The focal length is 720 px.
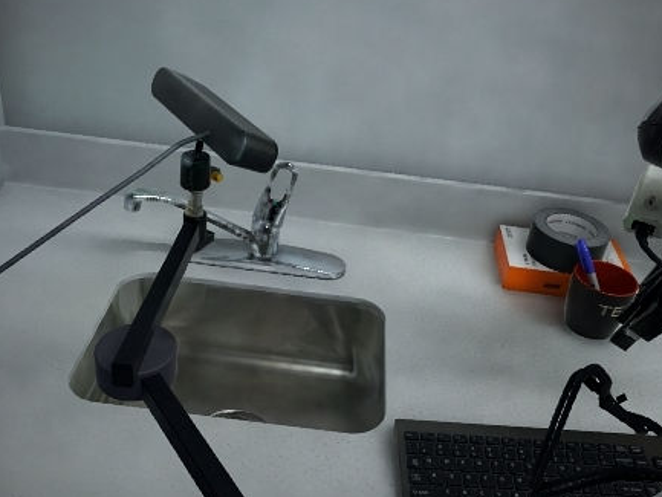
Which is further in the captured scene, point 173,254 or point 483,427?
point 483,427

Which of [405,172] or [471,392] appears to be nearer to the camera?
[471,392]

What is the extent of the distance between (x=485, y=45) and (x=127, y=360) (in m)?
0.79

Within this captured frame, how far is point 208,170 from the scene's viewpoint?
638mm

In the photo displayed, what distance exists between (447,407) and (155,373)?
483 millimetres

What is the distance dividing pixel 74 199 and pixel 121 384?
0.80m

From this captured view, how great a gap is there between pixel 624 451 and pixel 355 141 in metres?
0.60

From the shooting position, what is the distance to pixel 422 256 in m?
1.17

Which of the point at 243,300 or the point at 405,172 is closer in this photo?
the point at 243,300

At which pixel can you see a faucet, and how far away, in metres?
(268, 219), 1.047 metres

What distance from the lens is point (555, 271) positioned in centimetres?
109.3

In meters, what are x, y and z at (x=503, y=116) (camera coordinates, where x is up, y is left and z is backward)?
(0.204, -0.268, -1.125)

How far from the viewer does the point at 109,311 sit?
3.349ft

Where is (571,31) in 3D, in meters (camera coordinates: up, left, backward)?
(0.314, -0.348, -1.050)

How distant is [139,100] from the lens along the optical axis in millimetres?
1145

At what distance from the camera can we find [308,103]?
3.711 feet

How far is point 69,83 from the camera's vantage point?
113.7 centimetres

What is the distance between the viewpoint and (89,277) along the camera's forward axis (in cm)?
102.4
